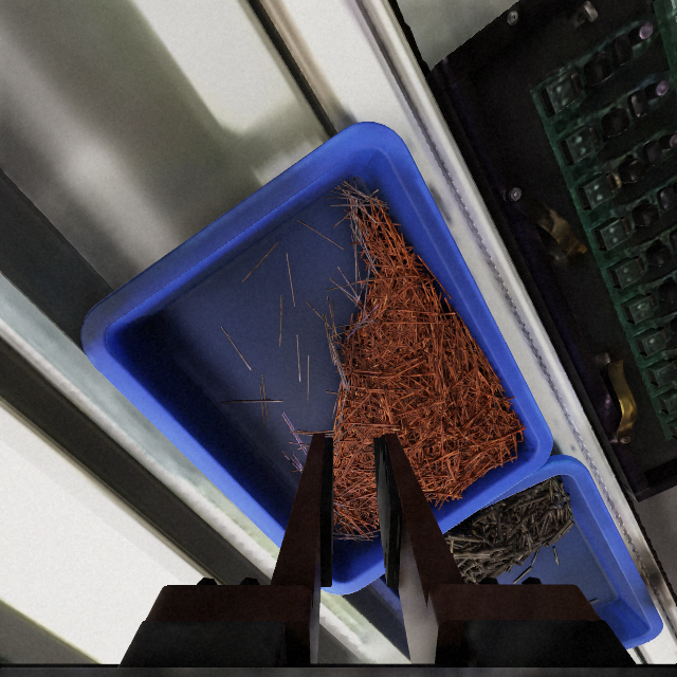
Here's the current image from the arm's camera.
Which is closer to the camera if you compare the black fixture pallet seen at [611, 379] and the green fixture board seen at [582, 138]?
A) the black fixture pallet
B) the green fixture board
B
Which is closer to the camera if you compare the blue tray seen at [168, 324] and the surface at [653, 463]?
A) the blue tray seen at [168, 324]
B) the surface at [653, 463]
A
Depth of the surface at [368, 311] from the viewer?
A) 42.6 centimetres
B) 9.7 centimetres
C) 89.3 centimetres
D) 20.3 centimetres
D
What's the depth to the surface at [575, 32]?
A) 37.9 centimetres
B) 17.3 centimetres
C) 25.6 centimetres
B
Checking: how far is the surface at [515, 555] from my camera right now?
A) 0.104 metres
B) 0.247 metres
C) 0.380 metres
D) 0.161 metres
B
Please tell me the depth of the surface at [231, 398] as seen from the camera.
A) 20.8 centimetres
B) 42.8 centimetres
A
